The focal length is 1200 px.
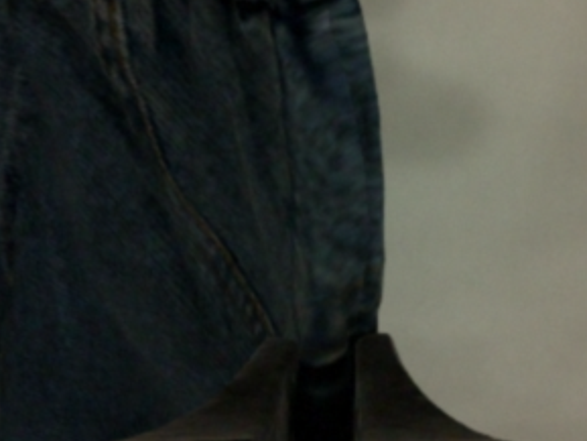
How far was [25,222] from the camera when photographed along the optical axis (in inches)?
13.75

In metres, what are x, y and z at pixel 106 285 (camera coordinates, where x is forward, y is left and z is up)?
(0.330, 0.051, -0.018)

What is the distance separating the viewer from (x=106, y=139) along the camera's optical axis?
0.300 m

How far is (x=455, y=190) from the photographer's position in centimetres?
38.0

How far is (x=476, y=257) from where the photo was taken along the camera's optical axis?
39.5 centimetres

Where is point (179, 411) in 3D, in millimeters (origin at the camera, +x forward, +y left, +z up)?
(331, 31, -52)

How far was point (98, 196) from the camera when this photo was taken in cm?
31.3

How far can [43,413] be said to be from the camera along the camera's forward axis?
385 mm

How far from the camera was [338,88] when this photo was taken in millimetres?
217

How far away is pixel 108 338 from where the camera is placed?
353 millimetres

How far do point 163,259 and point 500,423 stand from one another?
0.188m

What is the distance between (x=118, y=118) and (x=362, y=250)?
0.102 m

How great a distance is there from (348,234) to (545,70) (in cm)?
16.1

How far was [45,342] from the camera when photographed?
14.54 inches

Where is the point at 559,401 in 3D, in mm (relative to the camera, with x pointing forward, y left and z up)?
(432, -97, -66)

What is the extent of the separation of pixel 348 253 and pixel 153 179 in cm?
8.7
